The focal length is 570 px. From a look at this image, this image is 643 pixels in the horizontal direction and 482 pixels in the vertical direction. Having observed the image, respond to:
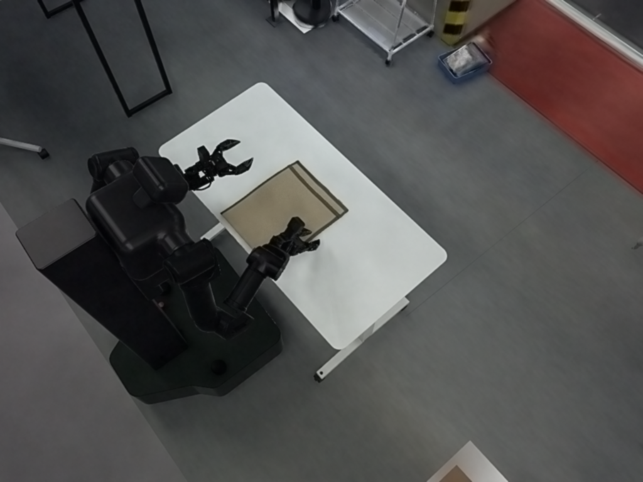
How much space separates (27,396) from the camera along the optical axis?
2.767 metres

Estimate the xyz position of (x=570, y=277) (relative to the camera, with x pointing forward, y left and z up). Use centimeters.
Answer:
(304.8, -133.9, -19.4)

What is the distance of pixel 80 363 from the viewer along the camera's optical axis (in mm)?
2839

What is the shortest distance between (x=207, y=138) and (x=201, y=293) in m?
1.015

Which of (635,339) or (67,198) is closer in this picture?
(635,339)

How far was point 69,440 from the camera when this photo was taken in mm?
2674

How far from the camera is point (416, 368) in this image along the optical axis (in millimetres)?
2827

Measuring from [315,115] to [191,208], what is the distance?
96.8 centimetres

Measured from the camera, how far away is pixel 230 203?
2.341 m

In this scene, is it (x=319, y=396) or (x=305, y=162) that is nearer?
(x=305, y=162)

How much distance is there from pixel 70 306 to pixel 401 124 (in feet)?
7.124

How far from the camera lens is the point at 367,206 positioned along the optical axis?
7.645 ft

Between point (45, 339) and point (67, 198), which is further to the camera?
point (67, 198)

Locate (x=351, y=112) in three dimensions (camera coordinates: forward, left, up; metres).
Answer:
(3.551, -0.187, 0.809)

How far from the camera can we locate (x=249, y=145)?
8.094ft

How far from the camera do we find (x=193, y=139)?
2.484 metres

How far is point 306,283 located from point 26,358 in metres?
1.631
